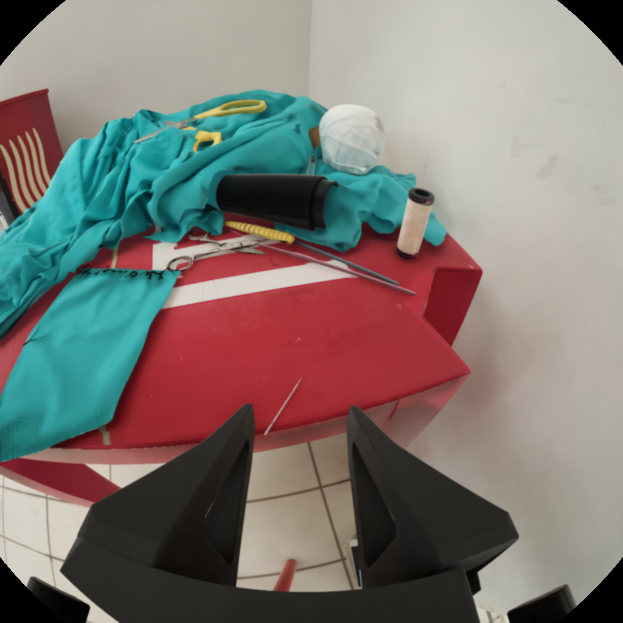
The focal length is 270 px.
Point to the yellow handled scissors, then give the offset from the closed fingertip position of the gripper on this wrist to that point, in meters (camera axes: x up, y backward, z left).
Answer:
(246,110), offset (0.289, -0.159, 0.075)

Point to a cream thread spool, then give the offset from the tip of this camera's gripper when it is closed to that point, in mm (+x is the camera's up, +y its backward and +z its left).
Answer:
(406, 247), offset (95, -101, -81)

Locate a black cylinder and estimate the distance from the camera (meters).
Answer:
(288,205), 0.199 meters

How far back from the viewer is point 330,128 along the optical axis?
26.5 cm

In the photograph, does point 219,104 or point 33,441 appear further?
point 219,104

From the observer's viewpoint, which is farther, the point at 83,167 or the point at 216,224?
the point at 83,167

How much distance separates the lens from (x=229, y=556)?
61 millimetres

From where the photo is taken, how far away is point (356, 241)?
21.8 cm

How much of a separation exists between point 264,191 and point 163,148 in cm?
17.4

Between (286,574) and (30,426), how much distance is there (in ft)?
1.96

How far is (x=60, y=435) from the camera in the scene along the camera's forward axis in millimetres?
100

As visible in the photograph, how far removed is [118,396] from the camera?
0.12 m

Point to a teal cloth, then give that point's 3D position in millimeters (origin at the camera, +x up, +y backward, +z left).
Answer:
(210, 218), at (88, -237, 95)

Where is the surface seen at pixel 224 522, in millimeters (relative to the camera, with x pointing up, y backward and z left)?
(-72, -70, 30)

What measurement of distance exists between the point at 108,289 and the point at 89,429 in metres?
0.12

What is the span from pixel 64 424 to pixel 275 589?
495 mm

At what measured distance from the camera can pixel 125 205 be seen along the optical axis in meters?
0.26

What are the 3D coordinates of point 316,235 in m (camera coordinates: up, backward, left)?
(0.062, -0.218, -0.004)

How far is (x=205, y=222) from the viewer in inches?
9.26

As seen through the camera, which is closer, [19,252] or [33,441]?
[33,441]

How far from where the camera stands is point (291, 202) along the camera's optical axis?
197mm

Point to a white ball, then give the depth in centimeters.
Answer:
(362, 146), 26.7 centimeters
